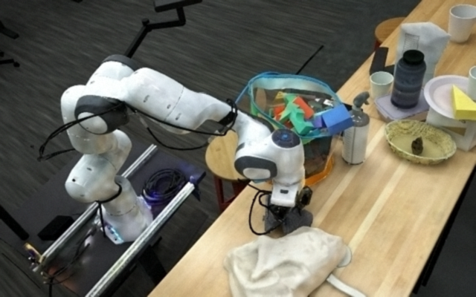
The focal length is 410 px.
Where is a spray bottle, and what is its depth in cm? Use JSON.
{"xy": [349, 151], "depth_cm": 137.7}
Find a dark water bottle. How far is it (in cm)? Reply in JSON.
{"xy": [403, 81], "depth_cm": 139.5}
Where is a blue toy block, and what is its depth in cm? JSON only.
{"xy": [335, 116], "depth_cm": 120.3}
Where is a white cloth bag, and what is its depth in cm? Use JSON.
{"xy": [307, 255], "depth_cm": 108.1}
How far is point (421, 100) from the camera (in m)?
1.509
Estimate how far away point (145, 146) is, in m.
1.720
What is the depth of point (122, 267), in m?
1.338
